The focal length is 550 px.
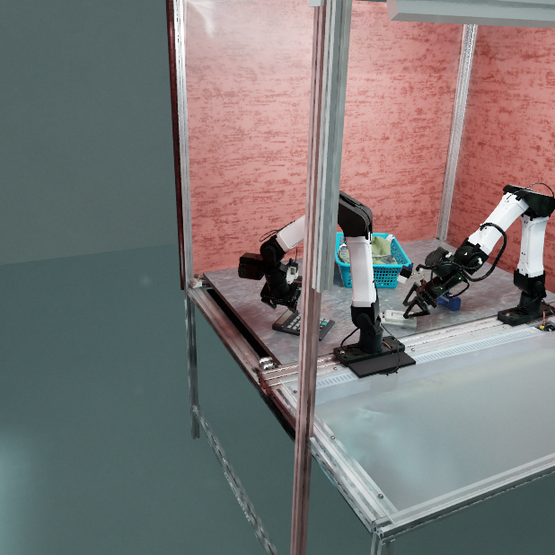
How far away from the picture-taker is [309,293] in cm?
106.5

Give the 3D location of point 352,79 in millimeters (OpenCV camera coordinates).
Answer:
(280, -739, 2054)

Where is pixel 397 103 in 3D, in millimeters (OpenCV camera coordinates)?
(476, -689, 2182)

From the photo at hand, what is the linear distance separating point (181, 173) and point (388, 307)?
2.753 ft

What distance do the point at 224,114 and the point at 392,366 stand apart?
1044 mm

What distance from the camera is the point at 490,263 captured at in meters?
2.31

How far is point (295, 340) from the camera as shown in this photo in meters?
1.61

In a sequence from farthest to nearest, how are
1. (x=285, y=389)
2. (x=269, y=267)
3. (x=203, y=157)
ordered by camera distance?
(x=203, y=157), (x=269, y=267), (x=285, y=389)

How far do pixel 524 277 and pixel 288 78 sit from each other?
1041 millimetres

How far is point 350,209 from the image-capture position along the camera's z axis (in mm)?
1356

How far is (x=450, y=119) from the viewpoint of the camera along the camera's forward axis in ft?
7.68

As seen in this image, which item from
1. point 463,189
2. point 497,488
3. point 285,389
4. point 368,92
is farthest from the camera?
point 463,189

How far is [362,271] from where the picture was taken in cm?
142.9

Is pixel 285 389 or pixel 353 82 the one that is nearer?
pixel 285 389

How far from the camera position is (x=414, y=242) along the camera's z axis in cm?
243.5

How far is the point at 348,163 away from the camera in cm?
218.9

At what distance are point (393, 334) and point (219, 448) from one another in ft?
2.72

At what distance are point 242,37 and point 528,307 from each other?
1281 millimetres

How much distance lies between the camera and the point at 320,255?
1.00 metres

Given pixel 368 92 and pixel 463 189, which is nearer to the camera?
pixel 368 92

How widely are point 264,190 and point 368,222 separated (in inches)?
30.38

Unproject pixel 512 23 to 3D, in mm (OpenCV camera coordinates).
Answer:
(454, -490, 1062)

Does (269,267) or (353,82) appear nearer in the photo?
(269,267)
